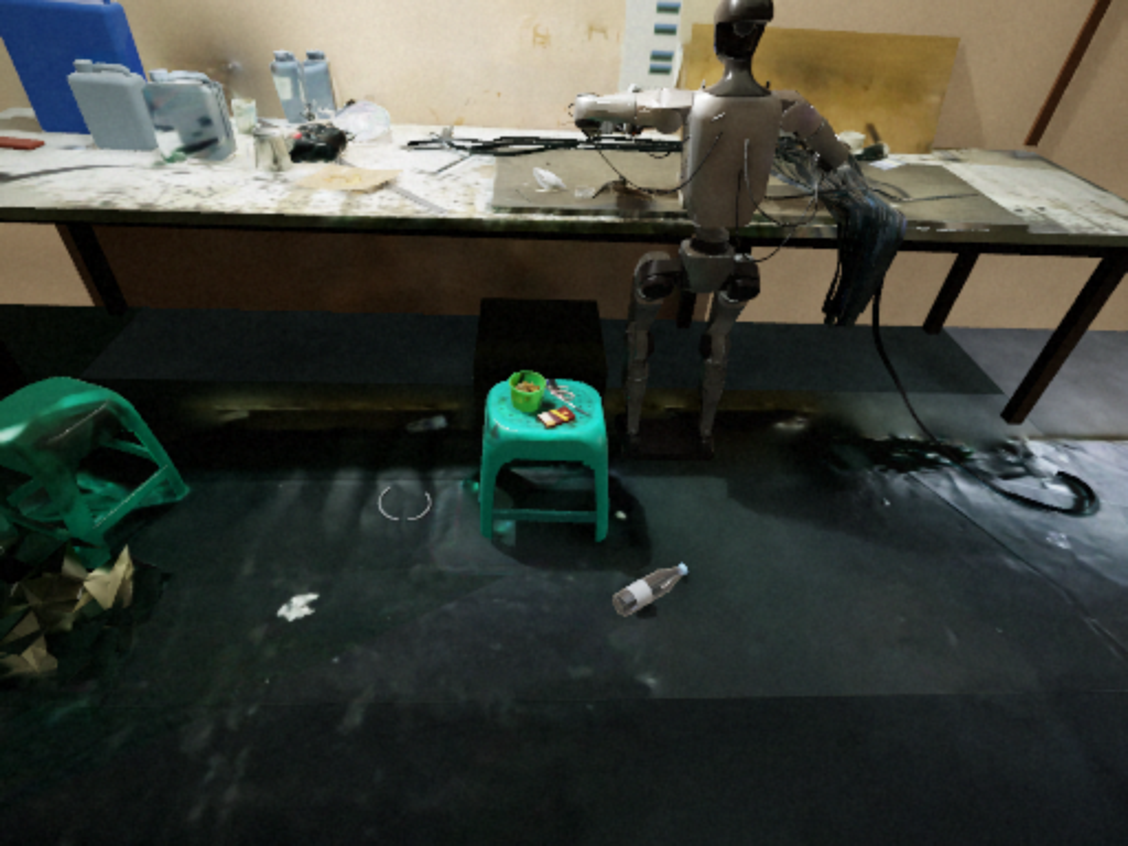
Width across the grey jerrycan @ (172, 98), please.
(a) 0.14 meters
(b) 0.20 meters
(b)

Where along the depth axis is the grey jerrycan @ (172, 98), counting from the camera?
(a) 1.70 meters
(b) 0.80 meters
(a)

